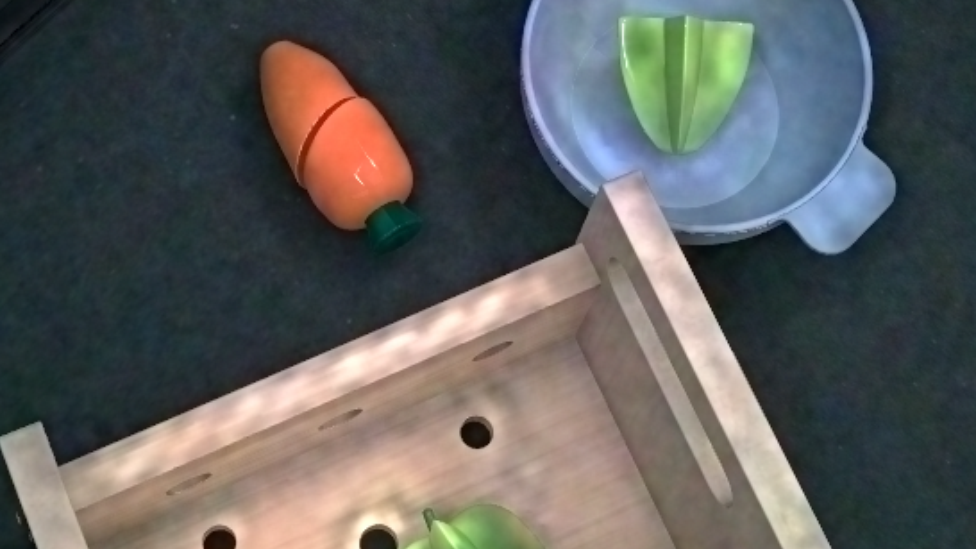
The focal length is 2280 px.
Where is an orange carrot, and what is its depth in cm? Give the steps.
Pixel: (351, 138)
Endpoints: (323, 122), (405, 244)
Size in the image = √((405 − 323)² + (244 − 122)²) = 147 px
True size ≈ 5.1 cm
Distance = focal length × true size ÷ size in the image = 2280 × 5.1 ÷ 147 = 79.1 cm
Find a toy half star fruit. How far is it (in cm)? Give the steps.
Pixel: (689, 81)
Endpoints: (625, 86), (741, 83)
Size in the image = √((741 − 625)² + (86 − 83)²) = 116 px
True size ≈ 4.0 cm
Distance = focal length × true size ÷ size in the image = 2280 × 4.0 ÷ 116 = 78.6 cm
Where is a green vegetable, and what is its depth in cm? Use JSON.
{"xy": [479, 540], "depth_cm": 72.2}
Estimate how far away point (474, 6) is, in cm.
83.3
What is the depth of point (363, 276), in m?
0.79
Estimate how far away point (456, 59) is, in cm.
82.5
